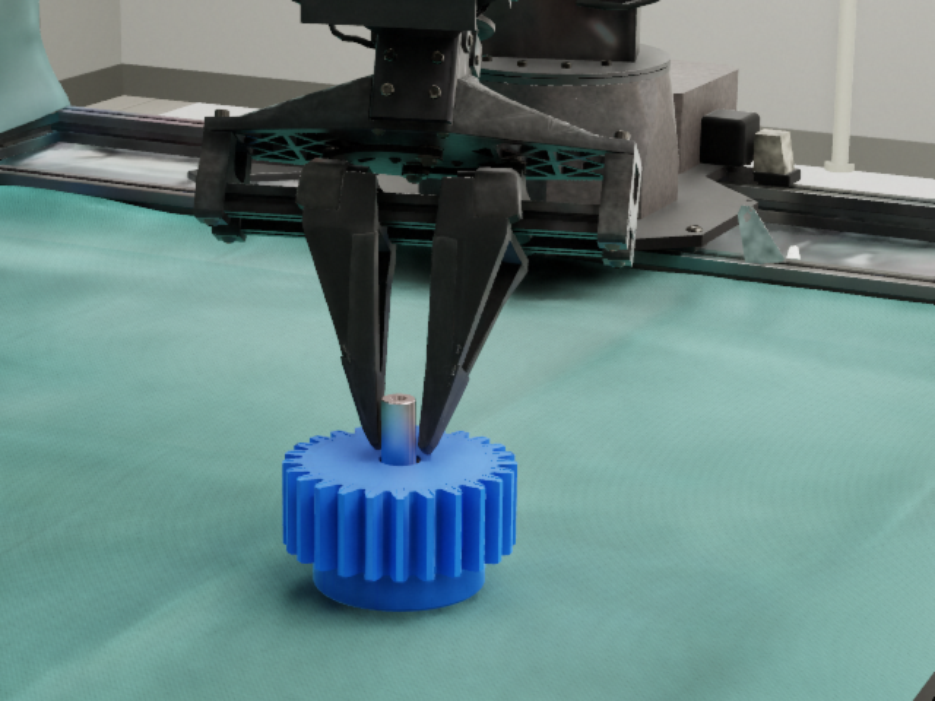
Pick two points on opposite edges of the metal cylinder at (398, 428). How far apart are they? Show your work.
True size ≈ 2.5 cm
Opposite edges: (398, 393), (398, 465)
Size in the image = 465 − 393 = 72 px
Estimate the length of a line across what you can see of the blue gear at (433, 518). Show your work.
True size ≈ 8.0 cm
Opposite edges: (282, 518), (515, 518)
Size in the image = 515 − 282 = 233 px
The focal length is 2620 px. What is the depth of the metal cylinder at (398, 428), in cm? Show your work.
Distance = focal length × true size ÷ size in the image = 2620 × 2.5 ÷ 72 = 91.0 cm
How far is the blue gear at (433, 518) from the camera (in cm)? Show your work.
Distance = focal length × true size ÷ size in the image = 2620 × 8.0 ÷ 233 = 90.0 cm
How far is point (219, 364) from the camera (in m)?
1.175
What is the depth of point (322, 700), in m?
0.818
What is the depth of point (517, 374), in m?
1.166
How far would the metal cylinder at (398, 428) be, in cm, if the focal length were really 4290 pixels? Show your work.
Distance = focal length × true size ÷ size in the image = 4290 × 2.5 ÷ 72 = 149.0 cm
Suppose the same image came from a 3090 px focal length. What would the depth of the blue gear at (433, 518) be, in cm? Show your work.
Distance = focal length × true size ÷ size in the image = 3090 × 8.0 ÷ 233 = 106.1 cm
